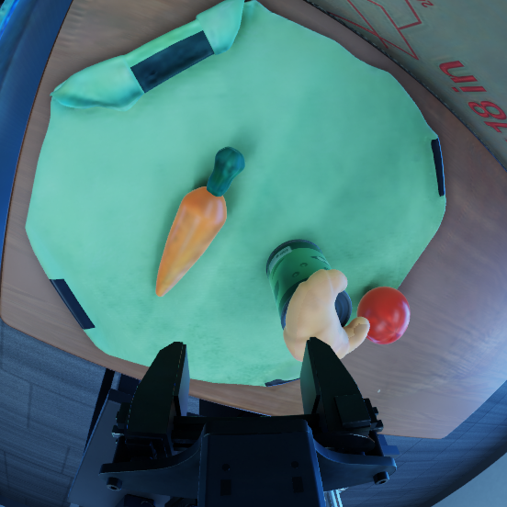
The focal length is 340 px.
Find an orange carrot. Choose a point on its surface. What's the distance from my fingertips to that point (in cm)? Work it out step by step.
Where the fingertips would meet: at (245, 355), depth: about 14.8 cm
Orange carrot: at (197, 217), depth: about 19.5 cm
Ahead = object depth - fingertip depth = 19.5 - 14.8 = 4.7 cm
Right of the fingertips: about -2.6 cm
Down from the fingertips: about -6.7 cm
Straight-line distance = sqrt(ahead^2 + right^2 + down^2) = sqrt(4.7^2 + (-2.6)^2 + (-6.7)^2) = 8.6 cm
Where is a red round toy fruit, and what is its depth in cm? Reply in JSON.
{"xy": [388, 327], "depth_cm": 22.8}
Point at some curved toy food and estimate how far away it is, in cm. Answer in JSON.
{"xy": [318, 321], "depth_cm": 16.9}
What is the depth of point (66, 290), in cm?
24.5
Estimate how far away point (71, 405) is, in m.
1.363
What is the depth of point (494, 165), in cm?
22.0
